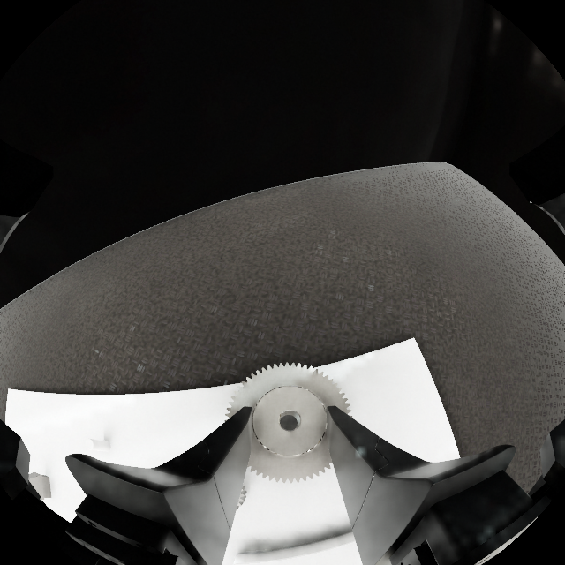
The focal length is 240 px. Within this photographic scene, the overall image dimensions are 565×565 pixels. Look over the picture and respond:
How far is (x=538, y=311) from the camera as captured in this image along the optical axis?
0.551ft

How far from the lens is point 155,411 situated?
124 millimetres

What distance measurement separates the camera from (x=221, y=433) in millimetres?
69

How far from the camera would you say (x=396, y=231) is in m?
0.237

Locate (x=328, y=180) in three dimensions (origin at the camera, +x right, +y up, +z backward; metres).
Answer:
(0.062, 0.137, -0.296)

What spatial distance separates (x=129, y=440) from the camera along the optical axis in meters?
0.109

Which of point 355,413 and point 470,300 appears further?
point 470,300

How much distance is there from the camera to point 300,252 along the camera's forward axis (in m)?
0.216

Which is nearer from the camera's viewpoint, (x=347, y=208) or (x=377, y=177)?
(x=347, y=208)

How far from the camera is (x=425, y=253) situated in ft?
0.713

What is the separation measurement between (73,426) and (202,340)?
13.1 cm

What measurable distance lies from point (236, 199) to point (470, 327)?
279 mm

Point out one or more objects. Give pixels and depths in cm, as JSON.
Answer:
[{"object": "large grey round gear", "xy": [278, 448], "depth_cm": 8.5}]

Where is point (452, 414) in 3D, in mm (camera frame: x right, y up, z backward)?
(122, -95, -123)

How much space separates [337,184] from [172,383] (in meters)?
0.289

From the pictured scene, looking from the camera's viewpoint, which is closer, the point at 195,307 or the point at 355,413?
the point at 355,413

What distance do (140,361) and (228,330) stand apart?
0.073m

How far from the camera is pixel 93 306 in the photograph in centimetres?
17.7
